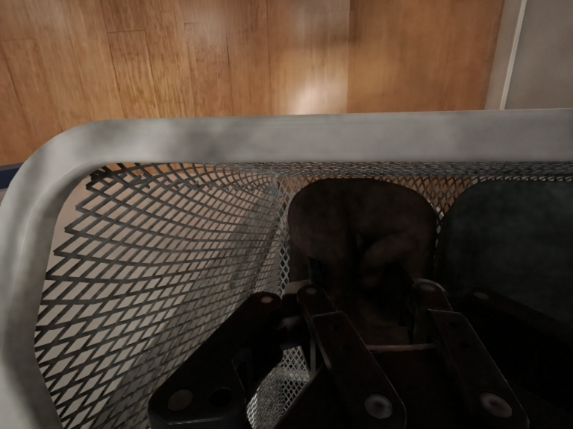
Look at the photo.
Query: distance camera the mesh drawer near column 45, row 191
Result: 0.074 m
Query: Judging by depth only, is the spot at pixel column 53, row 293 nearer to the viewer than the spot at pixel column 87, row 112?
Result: Yes
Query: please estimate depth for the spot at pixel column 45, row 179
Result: 0.074 m
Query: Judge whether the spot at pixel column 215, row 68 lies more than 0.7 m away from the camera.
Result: Yes
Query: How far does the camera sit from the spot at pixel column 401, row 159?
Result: 0.067 m
